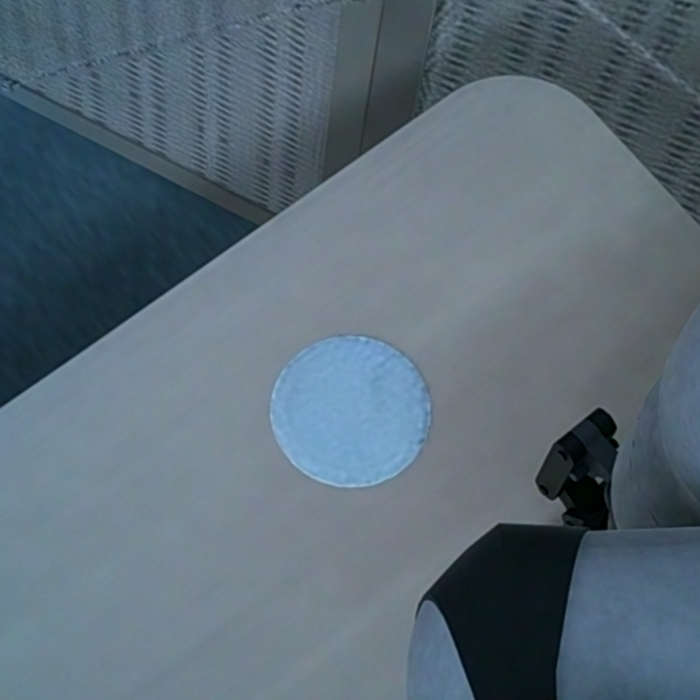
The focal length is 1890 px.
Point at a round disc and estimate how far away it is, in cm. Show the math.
Location: (367, 410)
Endpoints: (295, 355), (406, 467)
Apparent span = sqrt((406 - 295)^2 + (467 - 355)^2) = 158 px
True span: about 7.6 cm
Distance = focal length * true span / apparent span = 1890 * 7.6 / 158 = 90.9 cm
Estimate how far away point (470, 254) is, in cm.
93.1
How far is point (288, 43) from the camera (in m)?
1.40
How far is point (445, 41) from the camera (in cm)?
129.1
